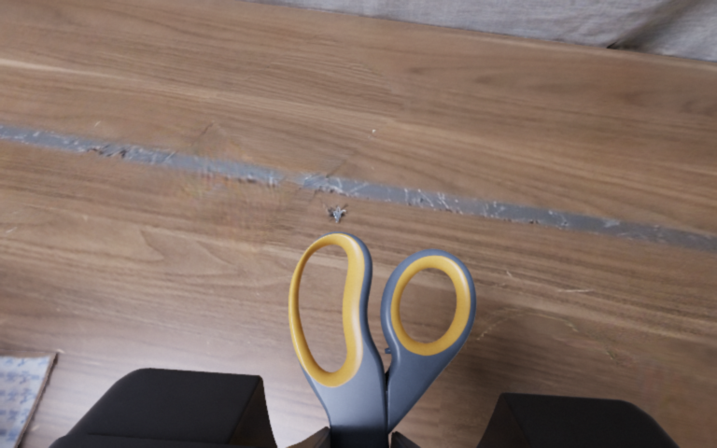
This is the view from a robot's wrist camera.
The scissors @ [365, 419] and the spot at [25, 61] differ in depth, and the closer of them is the scissors @ [365, 419].
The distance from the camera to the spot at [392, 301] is 15.5 centimetres.
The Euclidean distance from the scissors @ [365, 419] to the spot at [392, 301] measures 4.9 centimetres.
